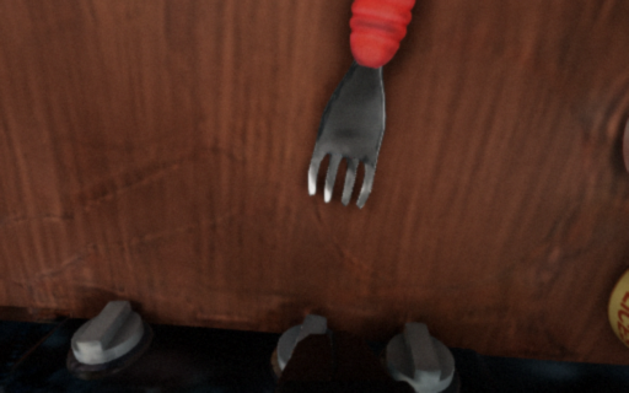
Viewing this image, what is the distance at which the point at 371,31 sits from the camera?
0.350 feet

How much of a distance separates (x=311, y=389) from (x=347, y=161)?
86mm

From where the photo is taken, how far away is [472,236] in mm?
145

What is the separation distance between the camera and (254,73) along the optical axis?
0.420 ft

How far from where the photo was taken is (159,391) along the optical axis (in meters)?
0.141

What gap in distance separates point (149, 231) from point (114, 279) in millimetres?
36

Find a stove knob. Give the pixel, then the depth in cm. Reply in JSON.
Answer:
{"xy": [98, 339], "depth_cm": 14.4}

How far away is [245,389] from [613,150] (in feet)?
0.567

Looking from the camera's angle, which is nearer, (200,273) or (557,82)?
(557,82)

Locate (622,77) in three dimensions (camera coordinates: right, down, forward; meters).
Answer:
(0.108, -0.042, 0.119)

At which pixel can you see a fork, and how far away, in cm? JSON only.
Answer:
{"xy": [370, 37], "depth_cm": 10.7}

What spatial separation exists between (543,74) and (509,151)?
0.095ft

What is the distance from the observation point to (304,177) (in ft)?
0.463

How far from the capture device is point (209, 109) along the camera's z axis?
134 millimetres

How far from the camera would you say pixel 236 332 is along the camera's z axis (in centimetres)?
17.0

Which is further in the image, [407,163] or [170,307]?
[170,307]

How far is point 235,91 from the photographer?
0.131 metres

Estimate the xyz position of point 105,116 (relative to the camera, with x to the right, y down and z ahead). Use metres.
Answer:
(-0.086, -0.033, 0.139)
